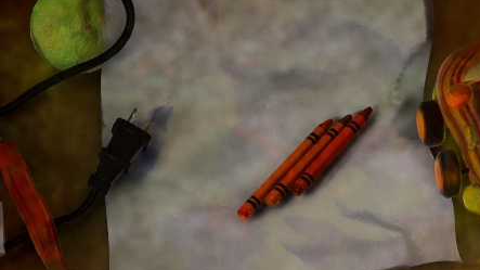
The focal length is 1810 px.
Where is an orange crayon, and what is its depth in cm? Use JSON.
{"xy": [319, 146], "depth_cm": 112.6}
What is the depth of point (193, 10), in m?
1.184
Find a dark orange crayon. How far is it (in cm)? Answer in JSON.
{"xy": [365, 114], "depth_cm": 114.2}
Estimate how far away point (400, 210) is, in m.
1.098
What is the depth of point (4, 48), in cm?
122.3
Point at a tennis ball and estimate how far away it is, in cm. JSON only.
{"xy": [65, 13], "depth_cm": 115.7}
